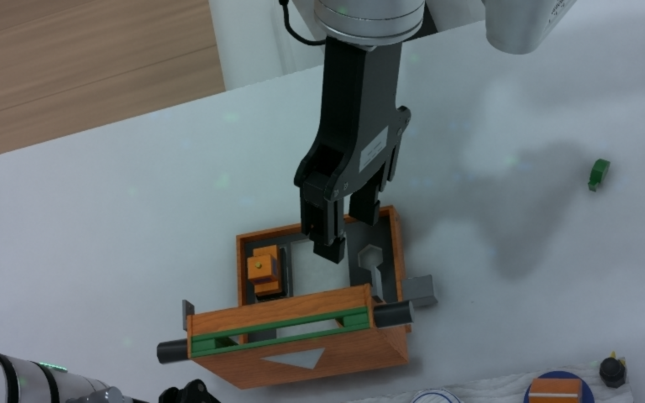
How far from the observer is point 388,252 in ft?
2.529

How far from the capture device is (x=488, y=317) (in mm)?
740

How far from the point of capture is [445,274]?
0.763 metres

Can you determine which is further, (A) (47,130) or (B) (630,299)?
(A) (47,130)

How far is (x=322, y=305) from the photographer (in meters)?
0.661

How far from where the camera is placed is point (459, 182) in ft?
2.584

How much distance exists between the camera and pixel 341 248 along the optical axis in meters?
0.643

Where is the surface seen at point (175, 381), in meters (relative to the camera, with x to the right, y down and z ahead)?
(-0.105, 0.129, 0.793)

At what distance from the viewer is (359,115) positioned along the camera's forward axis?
578 millimetres

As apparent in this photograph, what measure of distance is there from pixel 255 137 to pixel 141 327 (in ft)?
0.556

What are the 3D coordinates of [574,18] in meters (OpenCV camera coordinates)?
(0.185, -0.134, 0.813)

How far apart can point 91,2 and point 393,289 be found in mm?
1380

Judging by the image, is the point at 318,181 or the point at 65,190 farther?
the point at 65,190

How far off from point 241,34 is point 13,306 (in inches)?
26.25

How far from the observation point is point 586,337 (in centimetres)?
71.4

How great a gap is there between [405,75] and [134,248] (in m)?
0.245

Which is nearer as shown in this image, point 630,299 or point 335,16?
point 335,16

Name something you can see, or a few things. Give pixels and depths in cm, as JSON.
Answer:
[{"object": "penguin", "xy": [608, 368], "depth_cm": 63.3}, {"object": "orange blocky toy", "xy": [271, 265], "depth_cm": 77.1}]
